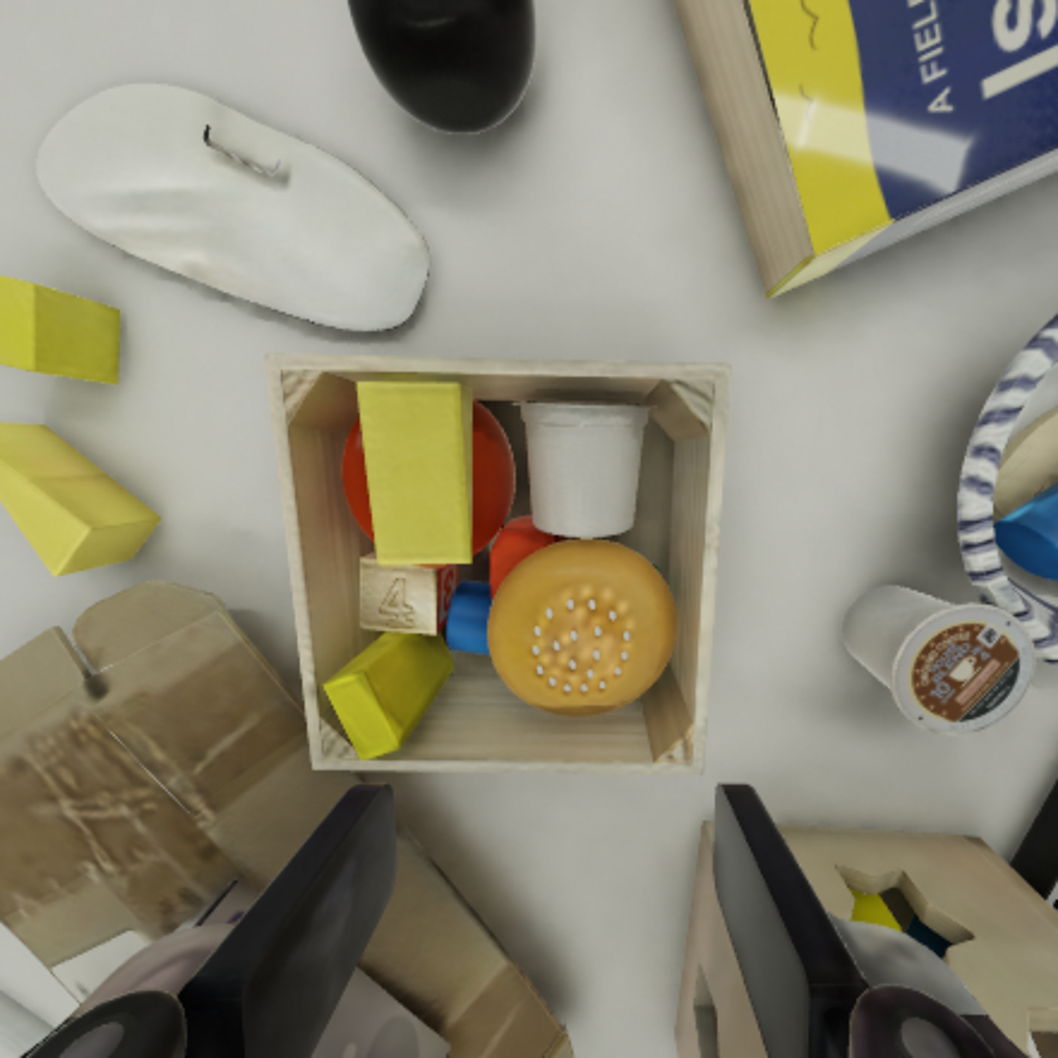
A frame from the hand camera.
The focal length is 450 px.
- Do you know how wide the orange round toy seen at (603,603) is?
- 0.068 meters
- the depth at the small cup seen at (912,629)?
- 0.159 meters
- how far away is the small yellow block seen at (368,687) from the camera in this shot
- 0.145 meters
